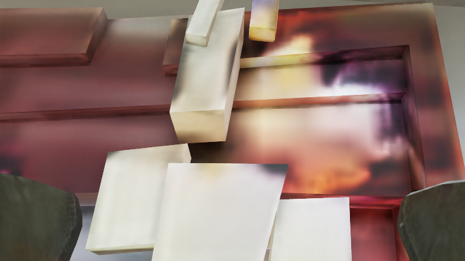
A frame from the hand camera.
forward gap from fingertips along the gripper's pointing direction to the spot at (391, 29) - 2.9 in
the spot at (359, 35) position wrt fingertips - Right: 1.9 in, then up: 0.7 in, then forward: 2.8 in
remaining stroke from the jaw tips to the spot at (124, 254) - 1.2 in
fingertip line-up move for the spot at (124, 254) - Left: 1.7 in, then down: 2.2 in
TCP lateral offset to the spot at (391, 29) - Right: 2.4 in
